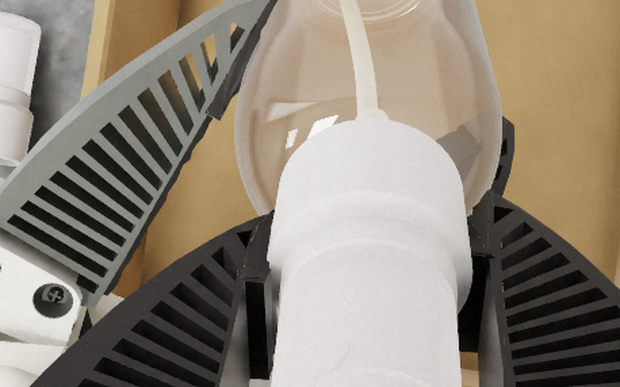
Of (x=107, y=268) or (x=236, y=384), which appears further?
(x=107, y=268)

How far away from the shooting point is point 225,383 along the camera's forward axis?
0.09 m

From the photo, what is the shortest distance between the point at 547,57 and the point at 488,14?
0.02 metres

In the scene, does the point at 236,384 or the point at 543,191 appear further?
the point at 543,191

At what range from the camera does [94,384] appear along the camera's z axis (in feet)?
0.28

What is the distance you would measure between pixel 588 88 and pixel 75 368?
0.690ft

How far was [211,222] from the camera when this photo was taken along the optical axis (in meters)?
0.28

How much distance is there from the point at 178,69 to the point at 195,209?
0.16 metres

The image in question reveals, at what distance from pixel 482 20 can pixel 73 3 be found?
0.431ft

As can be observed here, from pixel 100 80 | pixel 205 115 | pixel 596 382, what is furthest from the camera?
pixel 100 80

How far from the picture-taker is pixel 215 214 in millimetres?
285

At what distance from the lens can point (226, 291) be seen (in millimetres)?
99

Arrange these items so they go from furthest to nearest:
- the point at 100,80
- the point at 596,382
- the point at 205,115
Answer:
the point at 100,80
the point at 205,115
the point at 596,382

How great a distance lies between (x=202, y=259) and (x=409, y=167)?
0.083ft

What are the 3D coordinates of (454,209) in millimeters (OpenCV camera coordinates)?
(16, 2, 103)

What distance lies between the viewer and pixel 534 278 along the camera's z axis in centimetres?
10.0

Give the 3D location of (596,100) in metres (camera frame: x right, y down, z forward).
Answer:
(0.082, -0.027, 0.264)

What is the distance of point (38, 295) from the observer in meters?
0.14

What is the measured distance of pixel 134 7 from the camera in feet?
0.86

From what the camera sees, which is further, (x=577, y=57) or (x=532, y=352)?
(x=577, y=57)

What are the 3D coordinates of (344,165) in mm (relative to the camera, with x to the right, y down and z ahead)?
(4, -3, 102)

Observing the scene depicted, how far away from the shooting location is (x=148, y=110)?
133 millimetres

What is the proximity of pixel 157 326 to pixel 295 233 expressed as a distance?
0.058ft
